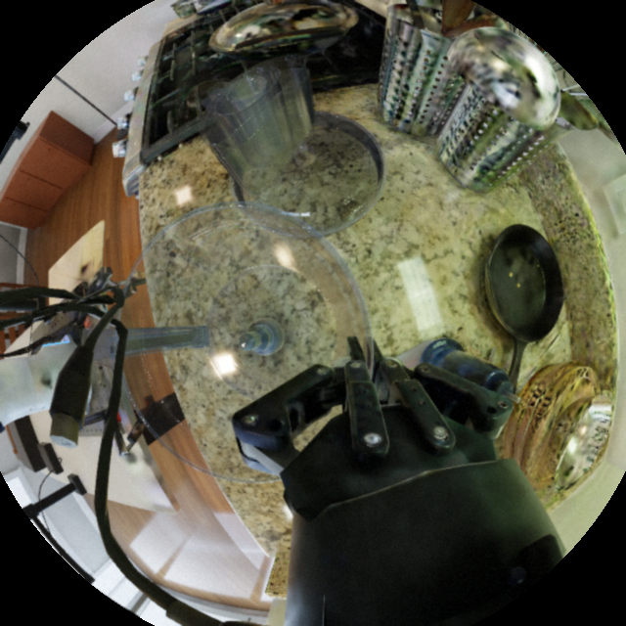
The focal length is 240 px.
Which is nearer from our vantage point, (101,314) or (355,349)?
(101,314)

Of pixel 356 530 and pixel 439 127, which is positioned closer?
pixel 356 530

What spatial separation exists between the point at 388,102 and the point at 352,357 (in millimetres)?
334

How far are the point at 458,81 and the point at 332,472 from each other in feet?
1.18

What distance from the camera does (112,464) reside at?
1.197ft

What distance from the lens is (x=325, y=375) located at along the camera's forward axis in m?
0.12

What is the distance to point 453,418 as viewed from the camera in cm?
10.4

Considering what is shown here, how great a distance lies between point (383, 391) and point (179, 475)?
1.90m

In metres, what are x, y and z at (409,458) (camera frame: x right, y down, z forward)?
(0.032, 0.049, 0.067)

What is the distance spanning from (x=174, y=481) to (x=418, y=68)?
222.2 cm

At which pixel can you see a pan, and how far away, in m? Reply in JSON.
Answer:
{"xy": [309, 46], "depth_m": 0.210}

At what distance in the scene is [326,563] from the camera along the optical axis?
0.03 m

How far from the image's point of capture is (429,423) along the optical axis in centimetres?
7.5

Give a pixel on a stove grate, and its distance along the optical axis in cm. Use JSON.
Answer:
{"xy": [175, 135], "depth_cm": 28.4}

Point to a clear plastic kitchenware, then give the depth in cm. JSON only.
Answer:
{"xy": [330, 181], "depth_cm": 24.3}

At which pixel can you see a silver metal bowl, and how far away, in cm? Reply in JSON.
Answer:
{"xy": [557, 435], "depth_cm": 15.3}

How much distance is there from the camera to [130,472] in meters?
0.36

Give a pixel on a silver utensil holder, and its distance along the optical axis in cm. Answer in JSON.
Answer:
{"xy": [466, 175], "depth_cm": 23.7}

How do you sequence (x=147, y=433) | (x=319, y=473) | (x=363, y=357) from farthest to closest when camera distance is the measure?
(x=147, y=433), (x=363, y=357), (x=319, y=473)

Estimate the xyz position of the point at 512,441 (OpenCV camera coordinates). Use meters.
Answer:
(0.276, 0.178, 0.220)

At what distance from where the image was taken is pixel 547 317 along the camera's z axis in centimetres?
23.3

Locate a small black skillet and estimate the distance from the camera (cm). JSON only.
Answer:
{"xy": [527, 269], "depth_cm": 25.0}

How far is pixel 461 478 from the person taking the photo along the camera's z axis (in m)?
0.03
